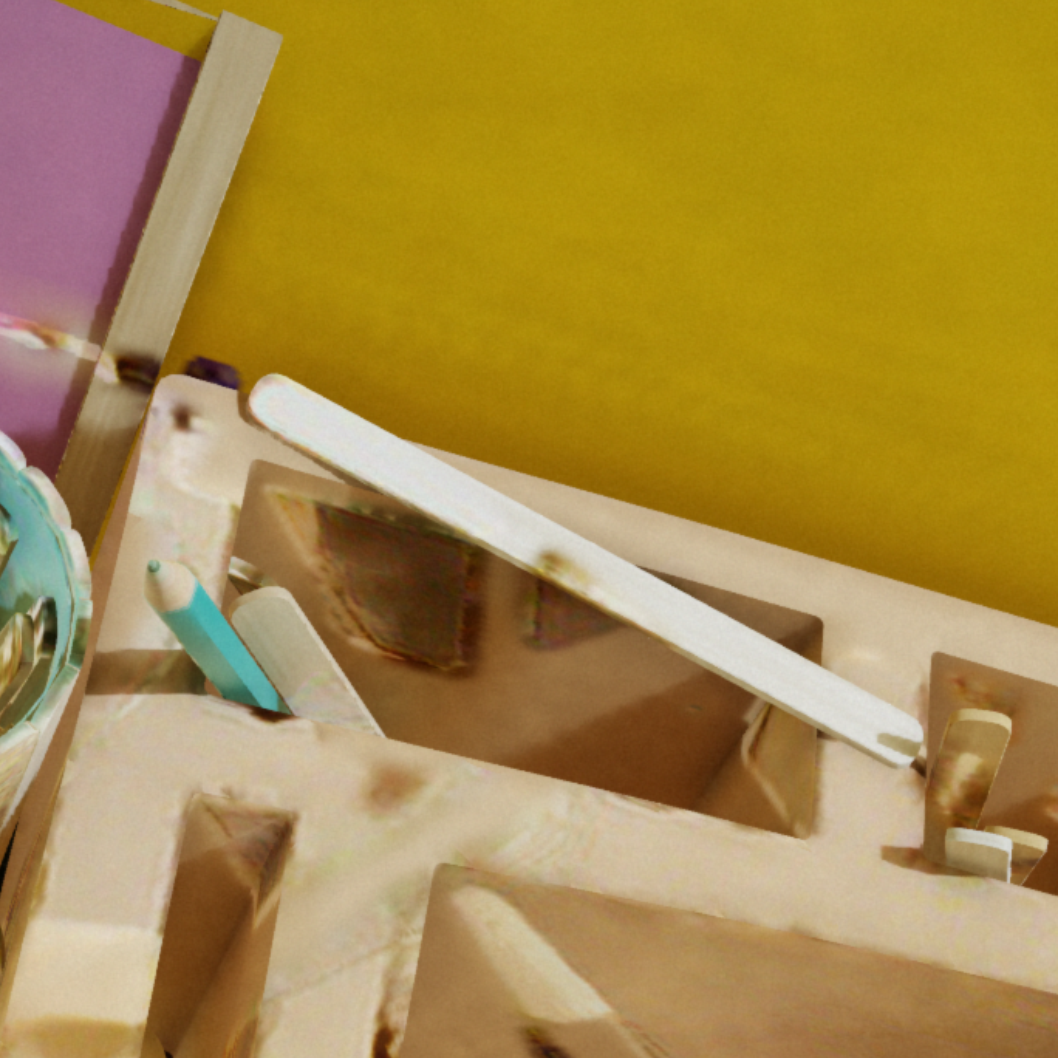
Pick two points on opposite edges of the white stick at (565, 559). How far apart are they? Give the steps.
Real span ≈ 12.2 cm
Opposite edges: (252, 390), (918, 751)
Span in the image = sqrt((918 - 252)^2 + (751 - 390)^2) = 758 px
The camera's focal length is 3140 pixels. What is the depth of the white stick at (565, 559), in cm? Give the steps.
Distance = focal length * real span / span in the image = 3140 * 12.2 / 758 = 50.5 cm
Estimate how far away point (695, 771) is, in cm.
56.5
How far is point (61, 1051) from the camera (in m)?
0.43
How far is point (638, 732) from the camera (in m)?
0.56
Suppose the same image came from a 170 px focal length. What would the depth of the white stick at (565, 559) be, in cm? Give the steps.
Distance = focal length * real span / span in the image = 170 * 12.2 / 758 = 2.7 cm
